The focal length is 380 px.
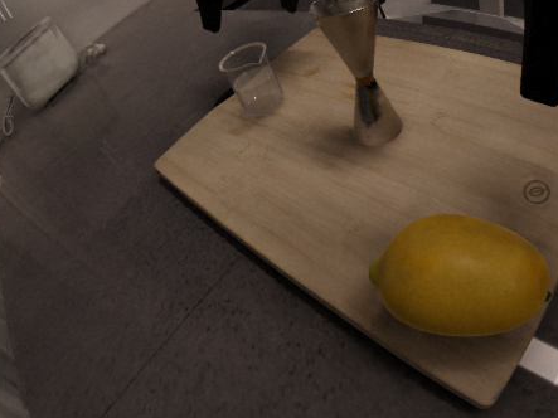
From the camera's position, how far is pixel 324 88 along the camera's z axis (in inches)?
13.99

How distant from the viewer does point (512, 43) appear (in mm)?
324

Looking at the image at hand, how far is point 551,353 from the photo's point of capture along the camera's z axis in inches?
6.26

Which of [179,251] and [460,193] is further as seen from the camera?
[179,251]

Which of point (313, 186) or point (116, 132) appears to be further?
point (116, 132)

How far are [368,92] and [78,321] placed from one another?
1.100ft

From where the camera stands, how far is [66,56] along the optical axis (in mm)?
853

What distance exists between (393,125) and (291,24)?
352mm

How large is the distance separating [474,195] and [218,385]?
0.21 m

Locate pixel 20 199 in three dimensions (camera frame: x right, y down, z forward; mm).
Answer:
(-470, -13, 572)

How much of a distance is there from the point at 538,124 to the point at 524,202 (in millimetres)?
79

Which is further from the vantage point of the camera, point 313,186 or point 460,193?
point 313,186

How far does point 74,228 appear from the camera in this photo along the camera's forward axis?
1.398ft

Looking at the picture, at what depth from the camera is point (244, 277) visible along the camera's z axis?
11.01 inches

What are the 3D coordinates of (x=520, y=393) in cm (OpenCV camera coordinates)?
(12.5, 10.3, 15.5)

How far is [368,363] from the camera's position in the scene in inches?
8.07

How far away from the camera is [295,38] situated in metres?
0.50
